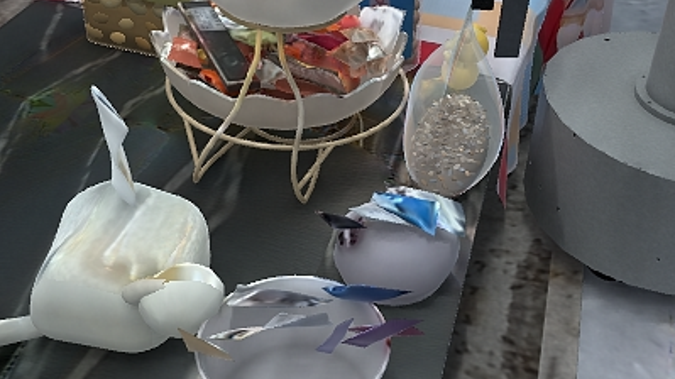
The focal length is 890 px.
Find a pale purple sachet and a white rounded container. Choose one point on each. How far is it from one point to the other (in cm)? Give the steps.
Pale purple sachet: pixel (335, 337), depth ≈ 68.5 cm
White rounded container: pixel (131, 305), depth ≈ 72.0 cm
Difference across the image ≈ 17.2 cm
Depth difference = 72.0 - 68.5 = 3.5 cm
Straight-line distance = √(difference across the image² + depth difference²) = √(17.2² + 3.5²) = 17.6 cm
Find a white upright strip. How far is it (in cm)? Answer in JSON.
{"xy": [119, 178], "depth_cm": 77.8}
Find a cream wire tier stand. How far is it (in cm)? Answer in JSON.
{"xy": [300, 119], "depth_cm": 90.2}
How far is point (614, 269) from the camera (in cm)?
145.4
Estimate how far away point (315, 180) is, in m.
1.011
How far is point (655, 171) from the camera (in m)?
1.337
